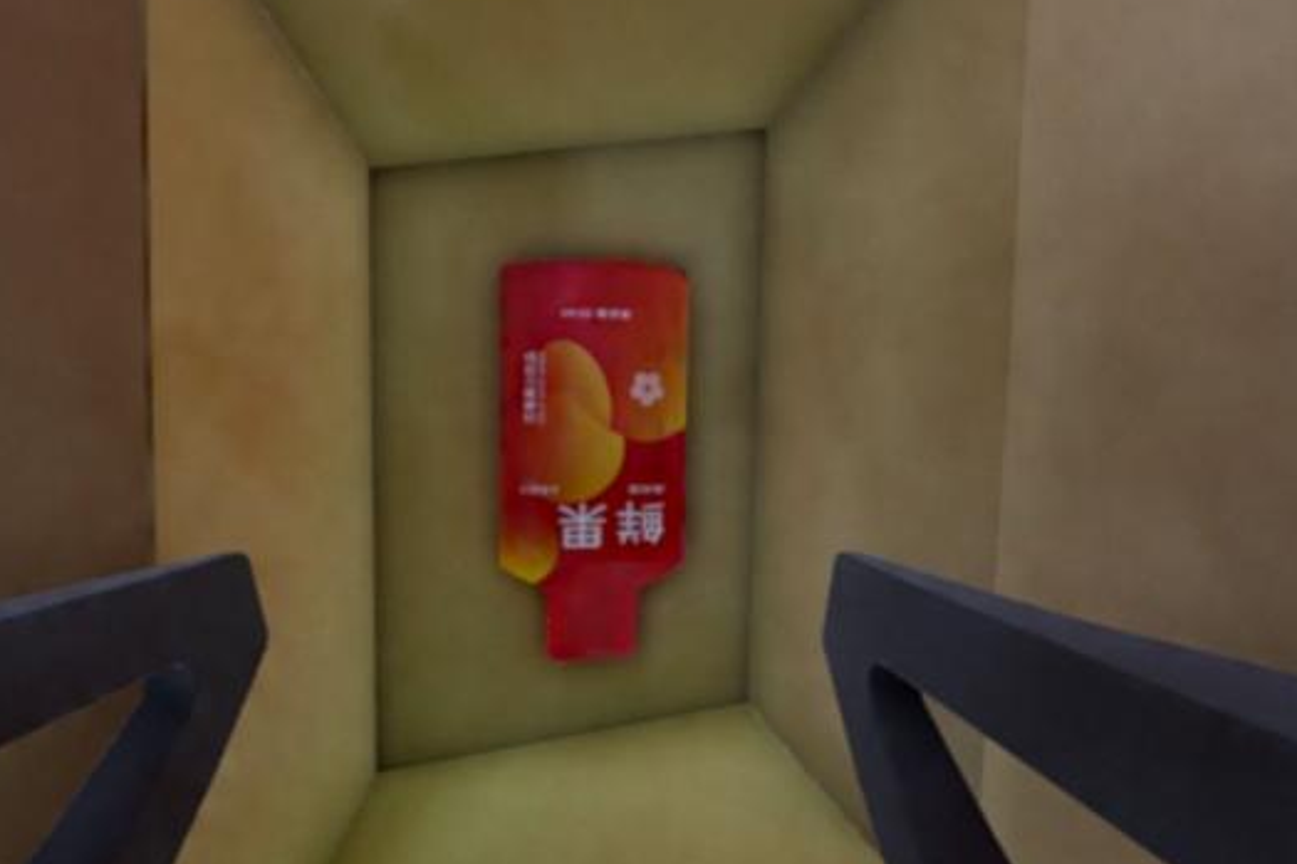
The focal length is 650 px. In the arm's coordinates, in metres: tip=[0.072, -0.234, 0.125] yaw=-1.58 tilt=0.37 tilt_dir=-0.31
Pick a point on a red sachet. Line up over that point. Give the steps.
Red sachet: at (565, 464)
Going straight down, the gripper lands at: (536, 489)
Error right in the picture ≈ 0.010 m
Error up in the picture ≈ 0.009 m
Picture right, in the arm's axes = (cos(yaw), sin(yaw)) = (cos(-1.58), sin(-1.58)) = (-0.009, -1.000)
Picture up, in the arm's axes = (-sin(yaw), cos(yaw)) = (1.000, -0.009)
Move = error right × picture right + error up × picture up = 0.010 × (-0.009, -1.000) + 0.009 × (1.000, -0.009) = (0.009, -0.010) m
Goal = tip + move = (0.072, -0.234) + (0.009, -0.010) = (0.081, -0.244) m
Distance to move = √(0.009² + (-0.010)²) = 0.013 m
Lined up already (within 0.02 m)? 0.013 < 0.02, so yes
